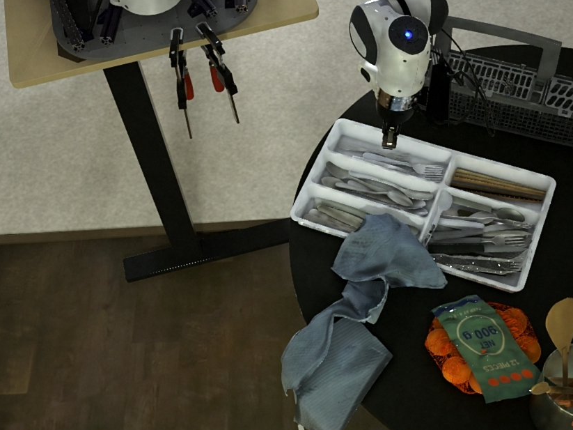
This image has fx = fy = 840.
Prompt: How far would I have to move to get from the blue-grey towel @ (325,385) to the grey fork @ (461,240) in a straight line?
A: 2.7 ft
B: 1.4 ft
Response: B

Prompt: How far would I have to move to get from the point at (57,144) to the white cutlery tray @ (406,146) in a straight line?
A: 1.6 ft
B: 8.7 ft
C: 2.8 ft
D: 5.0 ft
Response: D

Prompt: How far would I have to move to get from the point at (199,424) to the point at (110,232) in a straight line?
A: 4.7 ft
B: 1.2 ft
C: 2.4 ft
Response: C

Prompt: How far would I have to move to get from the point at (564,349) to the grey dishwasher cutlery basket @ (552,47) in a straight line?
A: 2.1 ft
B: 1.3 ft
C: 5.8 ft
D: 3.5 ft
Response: A

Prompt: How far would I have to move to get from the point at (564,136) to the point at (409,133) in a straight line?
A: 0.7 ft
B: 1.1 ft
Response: B

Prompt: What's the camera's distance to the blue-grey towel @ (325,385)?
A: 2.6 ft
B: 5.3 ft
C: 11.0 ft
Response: B

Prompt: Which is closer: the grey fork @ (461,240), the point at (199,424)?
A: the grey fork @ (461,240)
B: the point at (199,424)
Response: A

